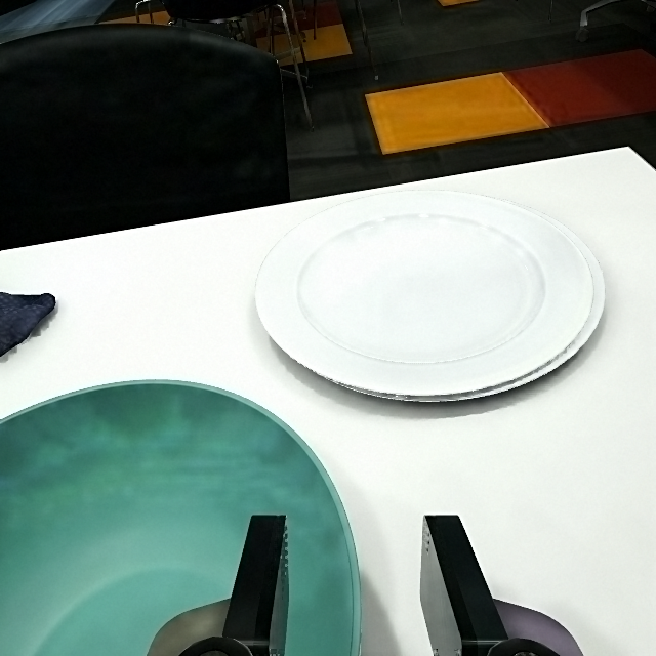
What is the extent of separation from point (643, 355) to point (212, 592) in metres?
0.225

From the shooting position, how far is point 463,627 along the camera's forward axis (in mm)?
89

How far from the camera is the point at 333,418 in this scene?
275mm

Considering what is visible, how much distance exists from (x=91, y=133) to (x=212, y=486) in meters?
0.568

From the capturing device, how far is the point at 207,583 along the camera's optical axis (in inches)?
8.65

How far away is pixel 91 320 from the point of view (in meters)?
0.360

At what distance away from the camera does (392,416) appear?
0.272m

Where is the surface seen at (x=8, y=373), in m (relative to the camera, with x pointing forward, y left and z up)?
(0.333, 0.187, -0.027)

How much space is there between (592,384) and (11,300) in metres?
0.348

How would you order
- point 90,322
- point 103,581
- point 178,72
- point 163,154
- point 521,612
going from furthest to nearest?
1. point 163,154
2. point 178,72
3. point 90,322
4. point 103,581
5. point 521,612

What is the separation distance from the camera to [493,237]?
358 millimetres

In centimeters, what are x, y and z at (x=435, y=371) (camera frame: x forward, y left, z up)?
(27.0, -5.1, -2.1)

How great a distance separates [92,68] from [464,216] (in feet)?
1.594

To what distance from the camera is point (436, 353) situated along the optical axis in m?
0.289

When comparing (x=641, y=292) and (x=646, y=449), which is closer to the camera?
(x=646, y=449)

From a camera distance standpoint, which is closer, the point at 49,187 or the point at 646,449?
the point at 646,449

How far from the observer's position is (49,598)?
22.0 centimetres
